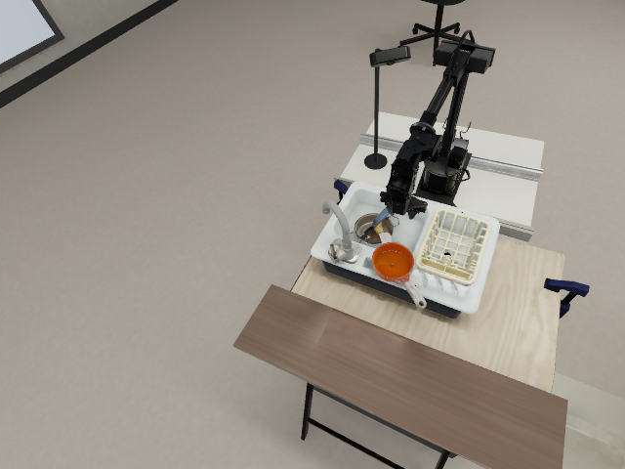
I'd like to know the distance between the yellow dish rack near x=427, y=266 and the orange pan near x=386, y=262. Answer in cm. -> about 9.1 centimeters
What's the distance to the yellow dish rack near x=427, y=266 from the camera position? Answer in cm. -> about 77.3 centimeters
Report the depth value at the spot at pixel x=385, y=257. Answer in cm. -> about 80.0 centimeters
